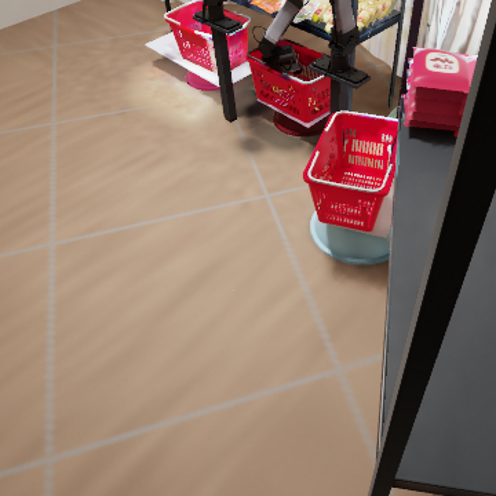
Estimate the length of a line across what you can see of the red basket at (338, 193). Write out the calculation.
Actual size ~ 39.7 cm
Opposite edges: (338, 225), (361, 113)
Size in pixels = sqrt((361 - 338)**2 + (225 - 113)**2) = 114 px
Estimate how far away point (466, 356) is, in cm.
99.3
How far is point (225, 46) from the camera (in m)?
2.069
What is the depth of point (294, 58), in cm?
206.4
